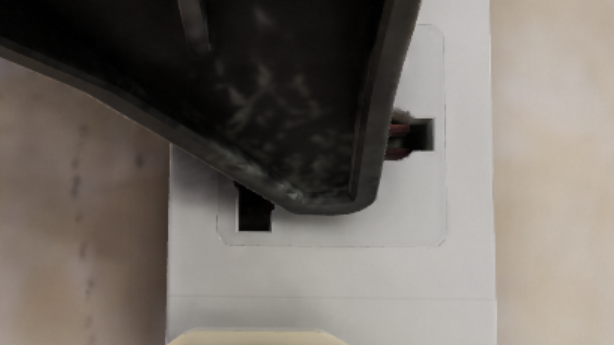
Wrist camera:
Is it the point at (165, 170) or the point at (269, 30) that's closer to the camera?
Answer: the point at (269, 30)
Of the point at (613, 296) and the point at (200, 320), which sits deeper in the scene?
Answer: the point at (613, 296)
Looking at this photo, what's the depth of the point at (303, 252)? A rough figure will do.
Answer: about 12 centimeters
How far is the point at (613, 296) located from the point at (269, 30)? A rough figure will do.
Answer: about 10 centimeters
